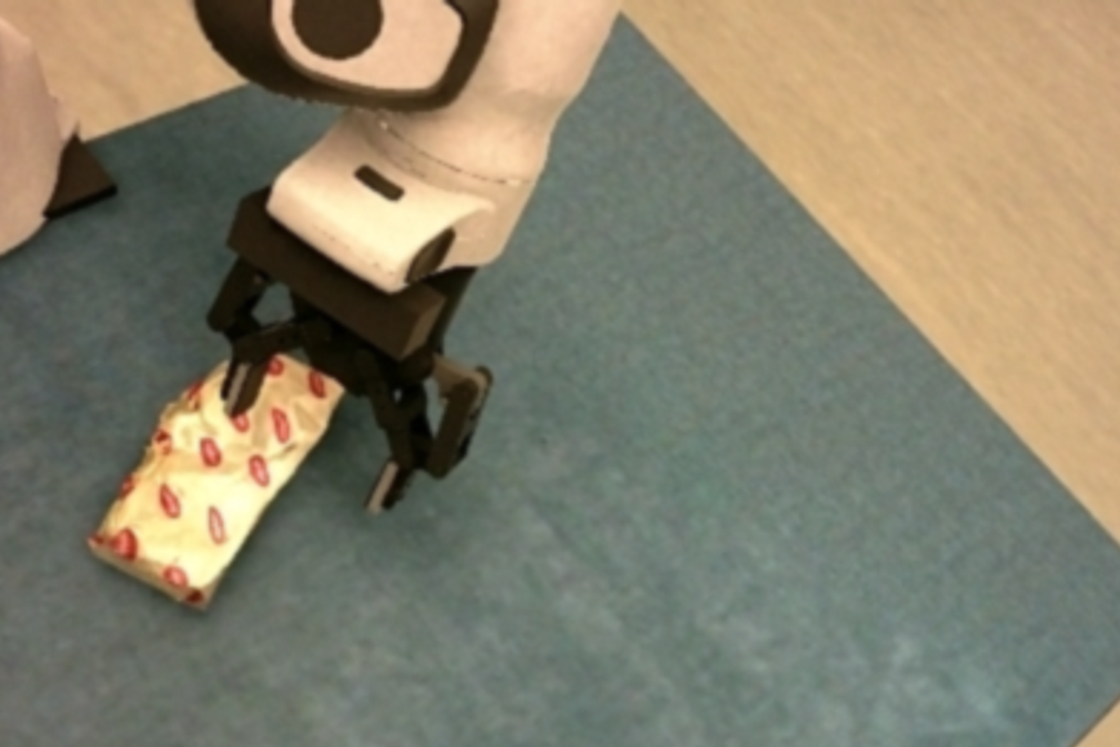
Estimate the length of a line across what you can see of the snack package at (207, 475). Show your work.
True span: about 15.4 cm
Endpoints: (139, 577), (287, 358)
Apparent span = sqrt((287 - 139)^2 + (577 - 358)^2) = 264 px
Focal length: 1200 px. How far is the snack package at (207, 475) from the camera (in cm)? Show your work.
Depth = focal length * true span / apparent span = 1200 * 15.4 / 264 = 70.0 cm
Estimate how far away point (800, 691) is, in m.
0.746
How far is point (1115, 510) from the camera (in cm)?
185.5
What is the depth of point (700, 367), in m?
0.831
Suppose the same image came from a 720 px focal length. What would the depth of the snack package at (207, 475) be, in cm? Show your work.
Depth = focal length * true span / apparent span = 720 * 15.4 / 264 = 42.0 cm
